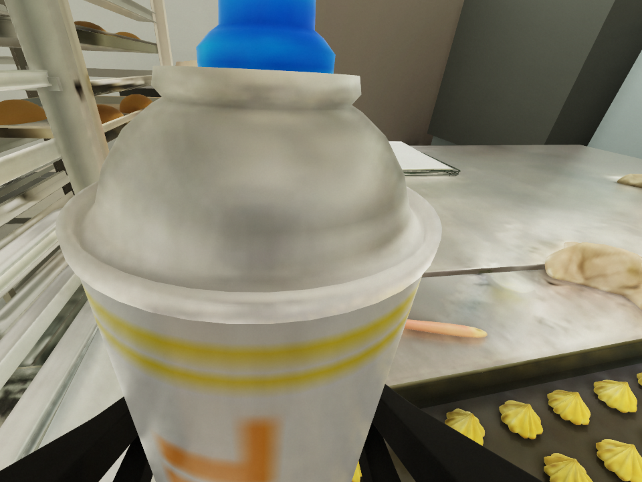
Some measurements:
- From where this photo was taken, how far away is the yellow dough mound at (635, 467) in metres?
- The camera is 0.291 m from the yellow dough mound at (635, 467).
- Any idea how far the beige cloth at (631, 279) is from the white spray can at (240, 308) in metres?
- I'd say 0.744 m.
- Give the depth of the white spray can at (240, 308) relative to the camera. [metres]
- That's 0.028 m.
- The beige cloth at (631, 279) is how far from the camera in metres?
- I'd say 0.560 m.
